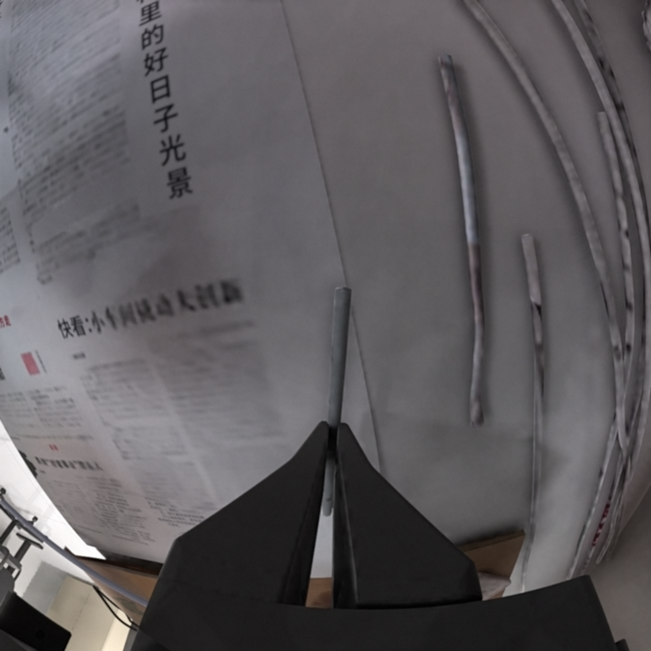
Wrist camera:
Given 20 cm, is the long thin curved rod at (554, 136) nearer the camera than that? Return JSON. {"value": true}
Range to the surface at (261, 61)? (in centimeters) Return JSON. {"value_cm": 9.0}
Range to the surface at (253, 407)? (in centimeters) Return JSON. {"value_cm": 14.2}
Checking: how far is the surface at (518, 299) from my camera right now? (in centimeters) Return JSON. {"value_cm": 11.9}
Tell me the distance from the camera to the surface at (551, 49). (in centimeters) Return JSON. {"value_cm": 7.8}
